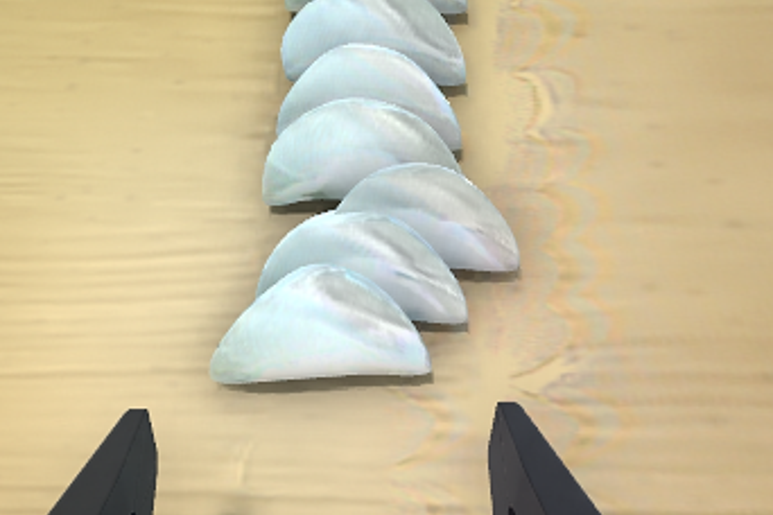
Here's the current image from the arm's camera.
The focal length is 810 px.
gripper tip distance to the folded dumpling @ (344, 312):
0.037 m
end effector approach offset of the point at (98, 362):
0.041 m
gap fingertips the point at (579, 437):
0.068 m
